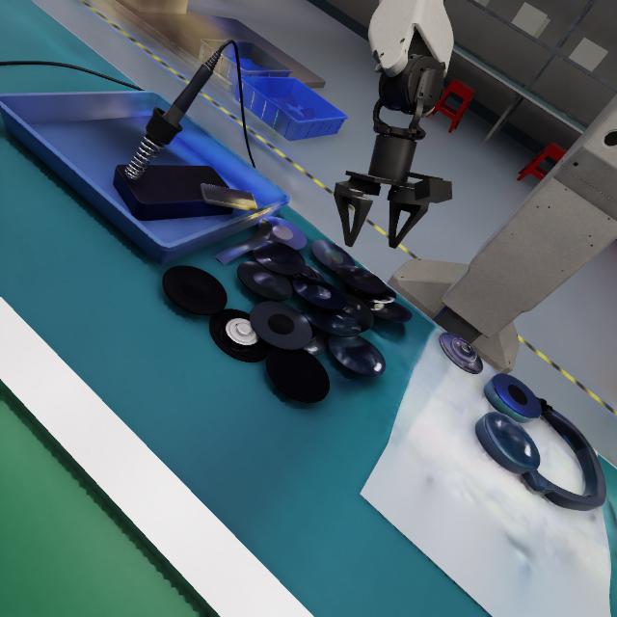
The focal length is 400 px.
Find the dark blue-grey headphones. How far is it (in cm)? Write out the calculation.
Location: (515, 450)
Endpoints: (493, 411), (606, 494)
Apparent span = sqrt((606 - 493)^2 + (494 - 411)^2) = 140 px
Actual span ≈ 17.4 cm
Distance = focal length * actual span / apparent span = 400 * 17.4 / 140 = 49.7 cm
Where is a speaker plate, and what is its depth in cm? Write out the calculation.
Location: (331, 254)
Endpoints: (312, 243), (344, 265)
Apparent span = sqrt((344 - 312)^2 + (265 - 243)^2) = 39 px
Actual span ≈ 6.2 cm
Distance = focal length * actual span / apparent span = 400 * 6.2 / 39 = 63.6 cm
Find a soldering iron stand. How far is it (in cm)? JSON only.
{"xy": [145, 187], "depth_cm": 52.9}
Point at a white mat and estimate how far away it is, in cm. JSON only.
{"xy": [484, 530], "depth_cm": 42.6}
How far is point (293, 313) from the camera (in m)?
0.499
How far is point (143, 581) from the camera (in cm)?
28.6
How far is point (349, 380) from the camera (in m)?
0.493
